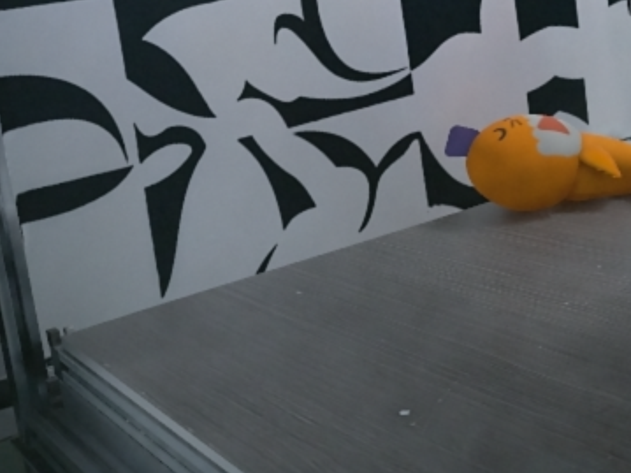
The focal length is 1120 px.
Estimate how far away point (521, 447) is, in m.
0.653
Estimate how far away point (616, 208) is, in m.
1.151
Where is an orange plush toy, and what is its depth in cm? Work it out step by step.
Pixel: (554, 171)
Opposite edges: (547, 116), (560, 200)
Size in pixels = √((560 − 547)² + (200 − 116)²) = 85 px
True size ≈ 8.9 cm
Distance = focal length × true size / size in pixels = 1120 × 8.9 / 85 = 117.3 cm
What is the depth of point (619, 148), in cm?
118.8
